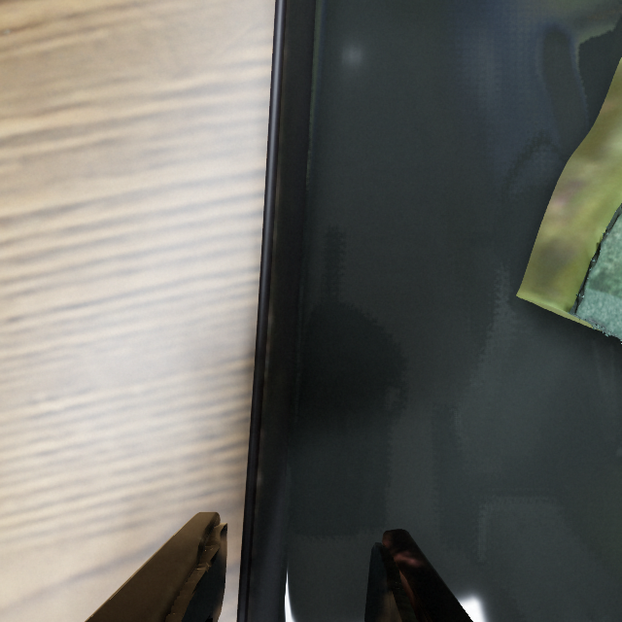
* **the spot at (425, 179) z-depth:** 5.3 in
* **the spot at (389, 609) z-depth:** 2.9 in
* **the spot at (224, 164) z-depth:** 5.5 in
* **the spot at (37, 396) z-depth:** 5.5 in
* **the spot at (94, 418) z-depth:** 5.6 in
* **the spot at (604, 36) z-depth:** 5.2 in
